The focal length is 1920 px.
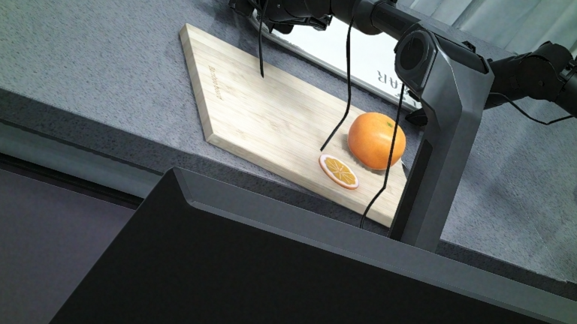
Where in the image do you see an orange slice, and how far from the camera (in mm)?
(333, 167), 2286 mm

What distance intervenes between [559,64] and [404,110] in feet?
0.86

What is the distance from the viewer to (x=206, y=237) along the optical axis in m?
1.01

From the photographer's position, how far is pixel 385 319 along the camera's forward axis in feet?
3.63

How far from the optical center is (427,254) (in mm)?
1125

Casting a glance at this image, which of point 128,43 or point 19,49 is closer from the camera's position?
point 19,49

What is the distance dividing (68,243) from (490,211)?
2.057 ft

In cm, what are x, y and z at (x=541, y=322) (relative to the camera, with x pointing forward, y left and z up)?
(115.7, -15.3, -9.7)

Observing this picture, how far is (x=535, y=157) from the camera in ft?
9.15

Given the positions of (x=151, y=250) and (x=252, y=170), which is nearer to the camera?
(x=151, y=250)

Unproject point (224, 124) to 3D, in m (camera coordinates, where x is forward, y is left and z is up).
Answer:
(2.201, 0.074, 0.043)

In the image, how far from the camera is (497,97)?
248.7 centimetres

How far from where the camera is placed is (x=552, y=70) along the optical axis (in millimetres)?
2418

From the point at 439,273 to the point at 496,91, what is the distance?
1.39 m

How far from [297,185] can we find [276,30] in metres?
0.37

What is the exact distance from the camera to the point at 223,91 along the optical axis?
89.31 inches

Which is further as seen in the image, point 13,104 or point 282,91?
point 282,91

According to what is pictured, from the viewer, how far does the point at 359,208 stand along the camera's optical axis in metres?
2.27
